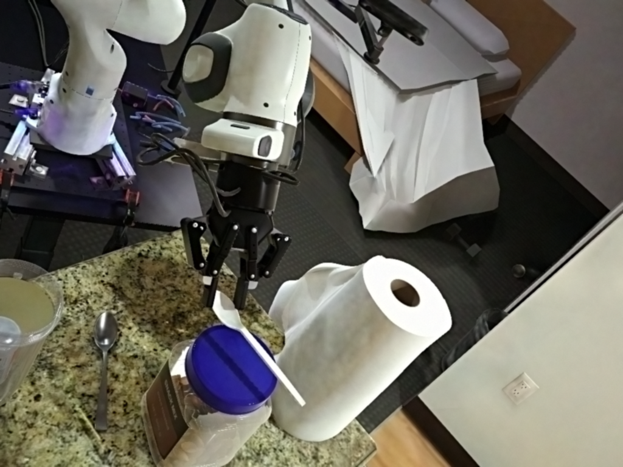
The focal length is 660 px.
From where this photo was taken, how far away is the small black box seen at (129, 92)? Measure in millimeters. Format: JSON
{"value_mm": 1690}

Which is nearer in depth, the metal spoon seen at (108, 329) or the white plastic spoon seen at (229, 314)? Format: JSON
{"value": "white plastic spoon"}

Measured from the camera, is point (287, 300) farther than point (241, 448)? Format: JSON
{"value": true}

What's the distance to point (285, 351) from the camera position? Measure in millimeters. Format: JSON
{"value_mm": 1001}

